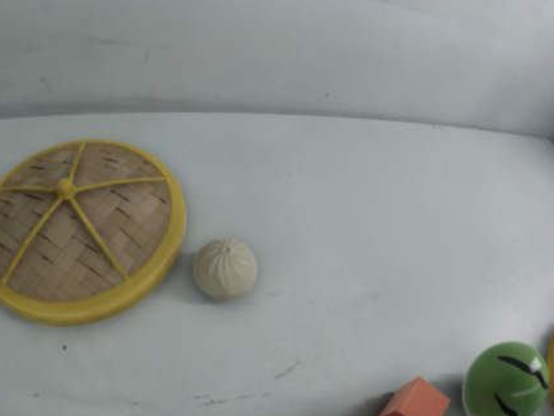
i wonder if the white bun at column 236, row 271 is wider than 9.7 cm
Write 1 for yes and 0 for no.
0
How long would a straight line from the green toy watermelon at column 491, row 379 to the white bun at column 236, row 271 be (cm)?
21.4 cm
